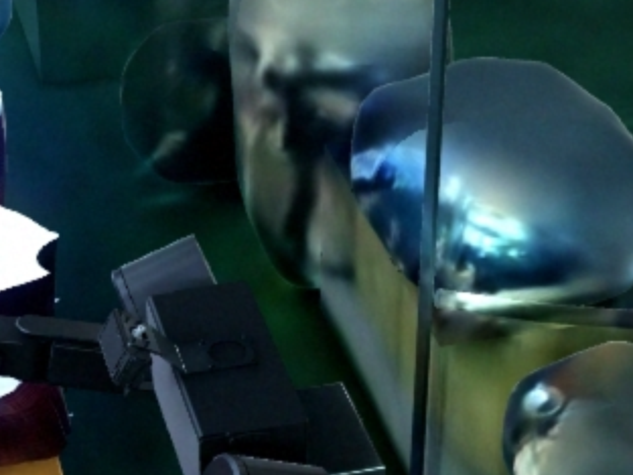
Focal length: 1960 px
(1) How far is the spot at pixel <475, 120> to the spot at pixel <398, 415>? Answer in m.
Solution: about 0.62 m
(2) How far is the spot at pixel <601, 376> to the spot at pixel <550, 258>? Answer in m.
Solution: about 0.37 m
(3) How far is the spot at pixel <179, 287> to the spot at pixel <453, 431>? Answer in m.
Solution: about 1.62 m
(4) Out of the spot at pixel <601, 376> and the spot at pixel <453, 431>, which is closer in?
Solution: the spot at pixel <601, 376>
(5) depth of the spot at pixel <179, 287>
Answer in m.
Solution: about 2.16 m
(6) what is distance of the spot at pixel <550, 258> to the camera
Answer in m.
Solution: about 3.51 m
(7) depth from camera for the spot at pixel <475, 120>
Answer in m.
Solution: about 3.73 m
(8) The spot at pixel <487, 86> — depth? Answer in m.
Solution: about 3.87 m
